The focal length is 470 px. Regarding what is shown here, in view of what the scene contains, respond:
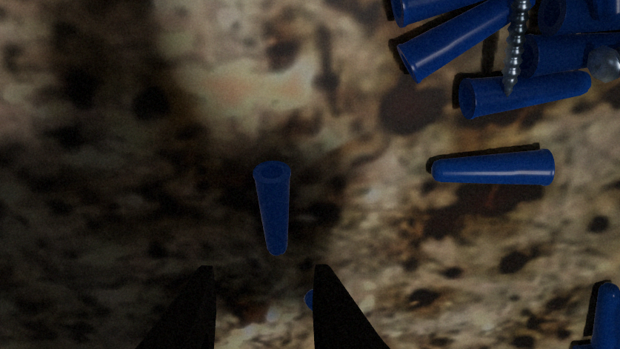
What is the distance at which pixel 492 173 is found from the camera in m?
0.12

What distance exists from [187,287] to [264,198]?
3.0 cm

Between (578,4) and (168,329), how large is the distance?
0.321 ft

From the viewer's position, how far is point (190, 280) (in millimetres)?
99

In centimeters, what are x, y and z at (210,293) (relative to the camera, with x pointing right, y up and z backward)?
(-2.2, -2.6, -10.2)

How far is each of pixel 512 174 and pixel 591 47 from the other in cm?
3.3

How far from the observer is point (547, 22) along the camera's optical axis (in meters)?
0.10

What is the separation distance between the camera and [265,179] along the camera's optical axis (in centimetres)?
11.3

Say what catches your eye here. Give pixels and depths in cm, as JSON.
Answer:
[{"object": "blue anchor", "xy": [273, 210], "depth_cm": 11.8}]

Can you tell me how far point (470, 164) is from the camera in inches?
4.61

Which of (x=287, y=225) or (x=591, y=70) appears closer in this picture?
(x=591, y=70)

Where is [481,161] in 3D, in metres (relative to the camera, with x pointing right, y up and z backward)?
(0.042, 0.003, -0.117)

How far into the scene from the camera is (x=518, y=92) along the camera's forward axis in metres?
0.10

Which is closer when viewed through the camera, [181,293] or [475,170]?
[181,293]

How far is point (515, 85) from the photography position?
0.10m

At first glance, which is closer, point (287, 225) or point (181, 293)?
point (181, 293)

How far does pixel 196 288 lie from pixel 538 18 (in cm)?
9.1

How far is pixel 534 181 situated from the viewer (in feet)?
0.38
